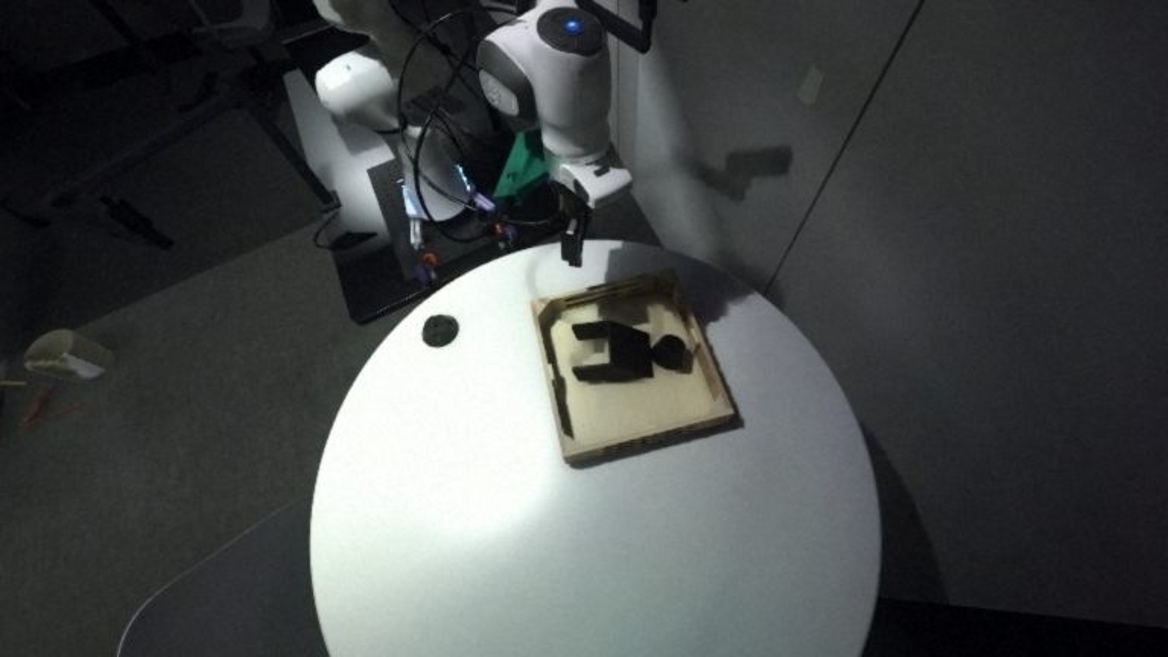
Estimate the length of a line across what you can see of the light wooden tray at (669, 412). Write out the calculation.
Real size ~ 30.5 cm
Edge pixels: (609, 281), (650, 442)
Apparent size = sqrt((650 - 609)**2 + (442 - 281)**2) = 166 px
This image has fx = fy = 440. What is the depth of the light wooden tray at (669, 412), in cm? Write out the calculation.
Depth = focal length * real size / apparent size = 440 * 30.5 / 166 = 80.8 cm
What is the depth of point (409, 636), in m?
0.63
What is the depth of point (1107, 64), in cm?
54.3
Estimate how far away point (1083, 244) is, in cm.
62.7
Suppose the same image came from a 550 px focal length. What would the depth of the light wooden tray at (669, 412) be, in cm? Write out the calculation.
Depth = focal length * real size / apparent size = 550 * 30.5 / 166 = 101.1 cm
